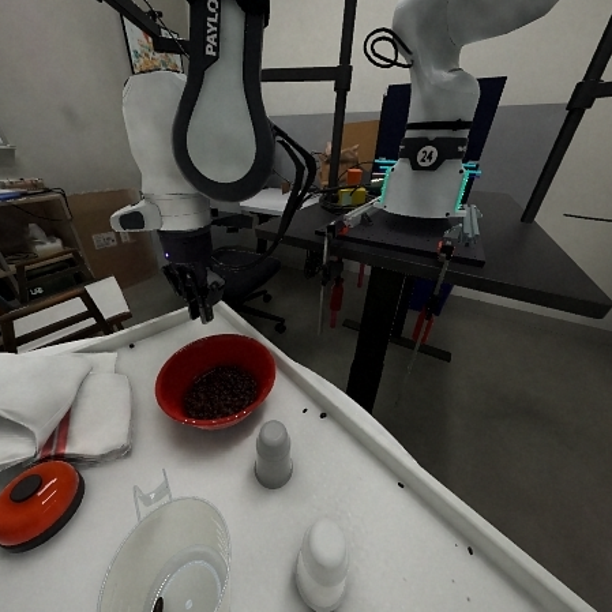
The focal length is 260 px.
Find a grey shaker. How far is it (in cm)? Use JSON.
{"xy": [276, 470], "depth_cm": 27.2}
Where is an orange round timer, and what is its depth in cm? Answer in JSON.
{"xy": [33, 517], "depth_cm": 23.4}
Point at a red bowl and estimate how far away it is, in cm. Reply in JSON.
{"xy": [171, 389], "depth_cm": 36.0}
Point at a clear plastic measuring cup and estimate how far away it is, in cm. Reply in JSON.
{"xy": [145, 563], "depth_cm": 20.5}
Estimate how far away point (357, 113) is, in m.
1.781
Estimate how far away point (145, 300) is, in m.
1.994
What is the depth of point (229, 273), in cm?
140.2
